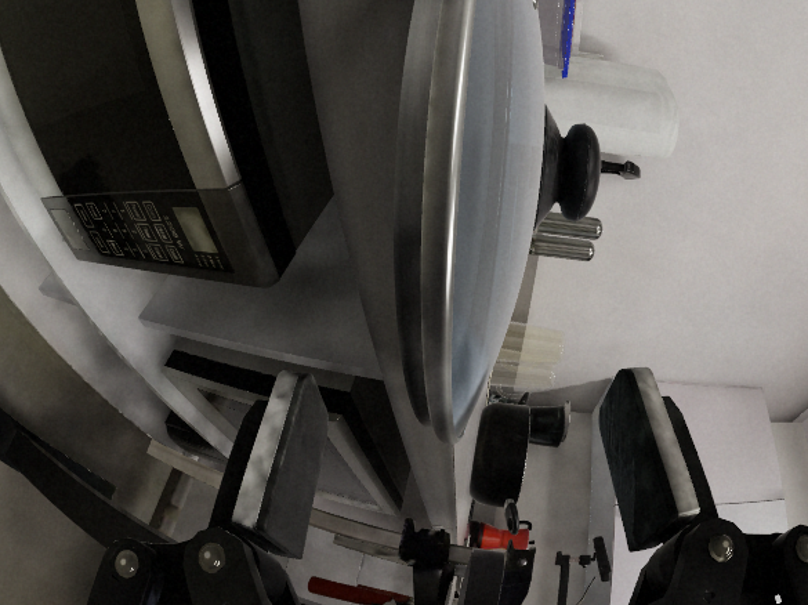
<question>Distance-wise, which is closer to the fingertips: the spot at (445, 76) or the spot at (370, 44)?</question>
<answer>From the fingertips, the nearer of the spot at (445, 76) and the spot at (370, 44) is the spot at (445, 76).</answer>
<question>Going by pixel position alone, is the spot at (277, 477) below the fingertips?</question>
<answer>Yes.</answer>
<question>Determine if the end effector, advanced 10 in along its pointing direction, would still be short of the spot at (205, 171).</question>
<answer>No.</answer>
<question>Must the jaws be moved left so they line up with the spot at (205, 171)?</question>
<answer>Yes.</answer>
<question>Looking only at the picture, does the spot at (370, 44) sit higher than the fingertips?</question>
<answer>Yes.</answer>
